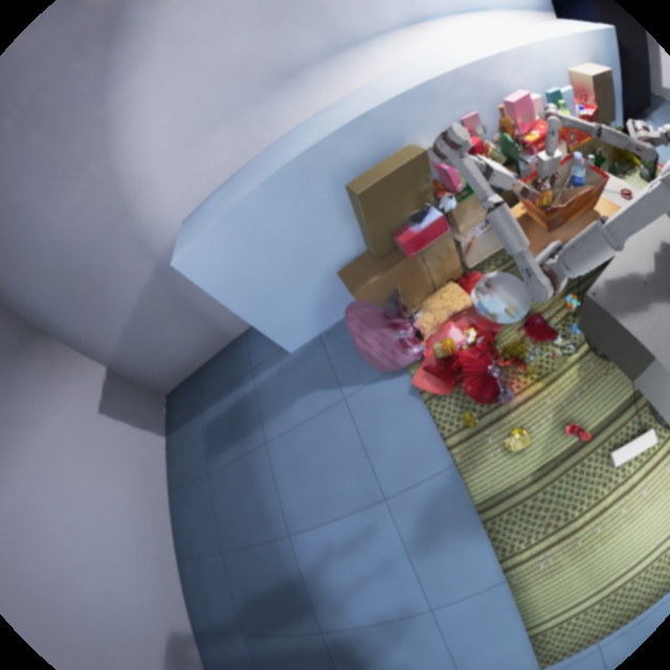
**Give me the depth of the brown carton located at x=360, y=283. I need it in centimeters. A rough figure will do. Reply in plain English.**
I'd say 120 centimetres.

**Give me the range from the camera to the red paper fan located at x=474, y=369. I need it in centimeters. A rough figure will do. Reply in plain English.**
Looks like 106 centimetres.

**Let me know the depth of the white power strip located at x=651, y=438. I need it in centimeters. A rough figure will do. Reply in plain English.**
Roughly 57 centimetres.

